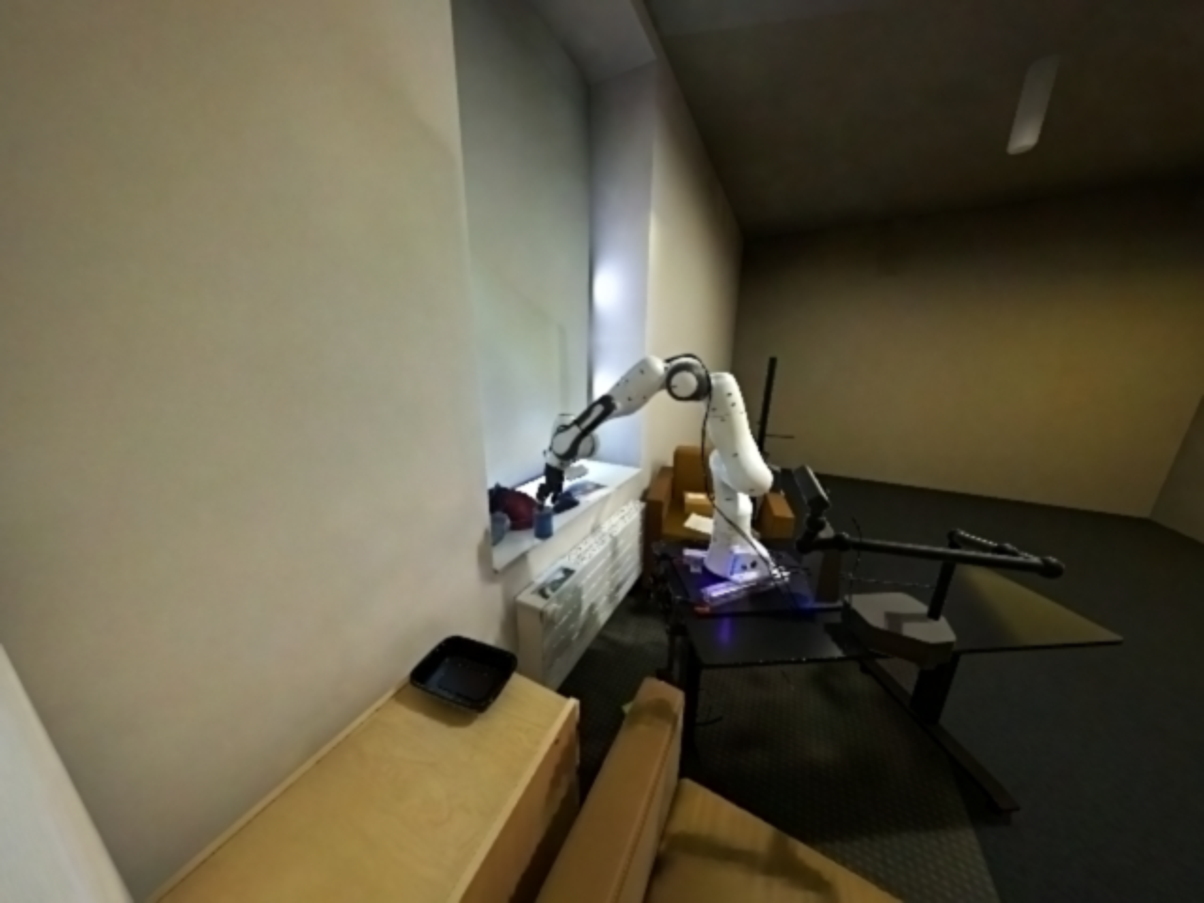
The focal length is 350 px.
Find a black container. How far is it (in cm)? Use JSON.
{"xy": [458, 683], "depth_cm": 81.3}
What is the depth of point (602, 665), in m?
1.739
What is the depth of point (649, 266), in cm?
200.8
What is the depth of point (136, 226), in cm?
47.4
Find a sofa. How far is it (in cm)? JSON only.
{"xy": [646, 776], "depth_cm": 67.3}
